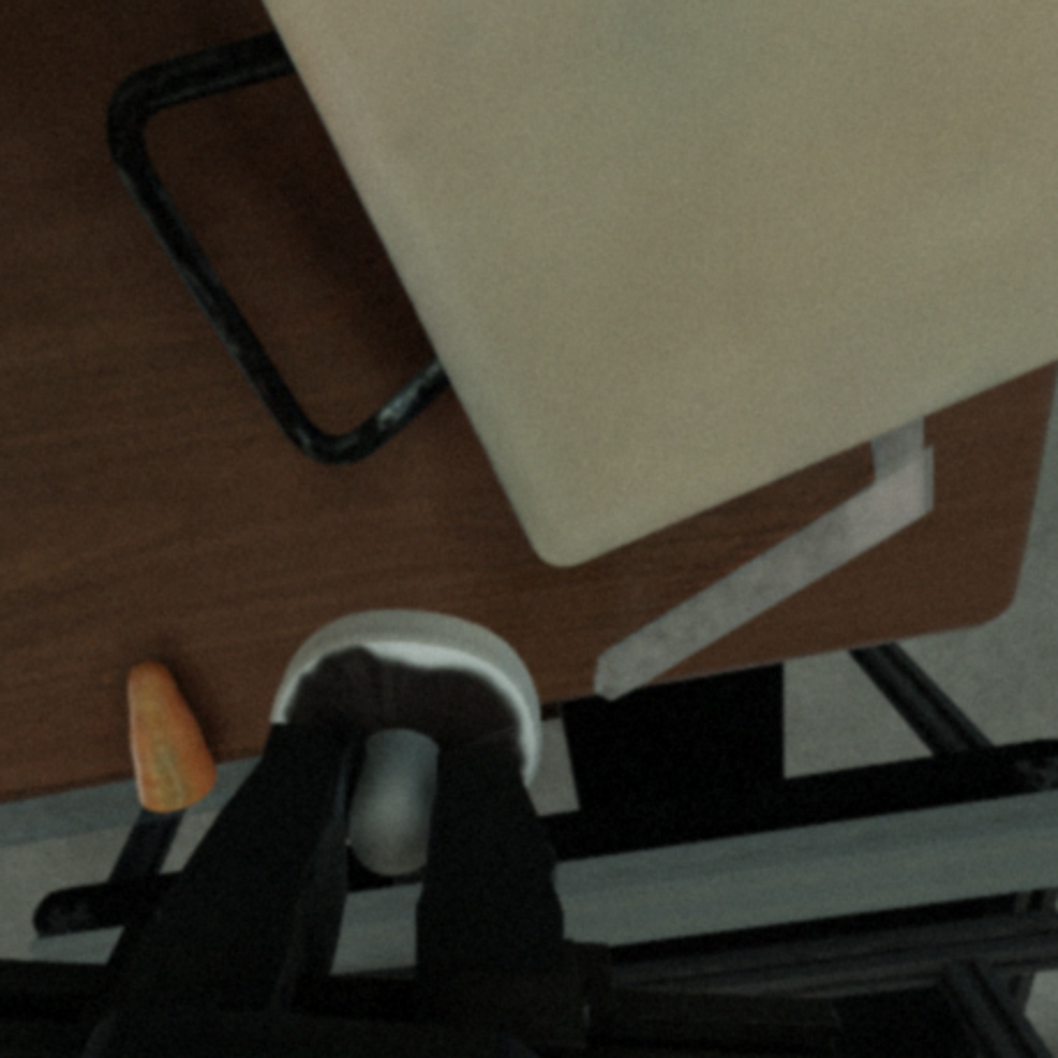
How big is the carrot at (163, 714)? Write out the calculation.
Physical span ≈ 6.1 cm
Opposite edges: (153, 661), (182, 808)
Span in the image = √((182 − 153)² + (808 − 661)²) = 150 px
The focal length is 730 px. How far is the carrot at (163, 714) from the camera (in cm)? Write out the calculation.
Depth = focal length × physical span ÷ span in the image = 730 × 6.1 ÷ 150 = 29.7 cm
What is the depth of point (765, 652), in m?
0.291
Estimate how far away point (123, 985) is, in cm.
6.9
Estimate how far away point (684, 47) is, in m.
0.112
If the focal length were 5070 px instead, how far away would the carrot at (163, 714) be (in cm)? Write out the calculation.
Depth = focal length × physical span ÷ span in the image = 5070 × 6.1 ÷ 150 = 206.2 cm
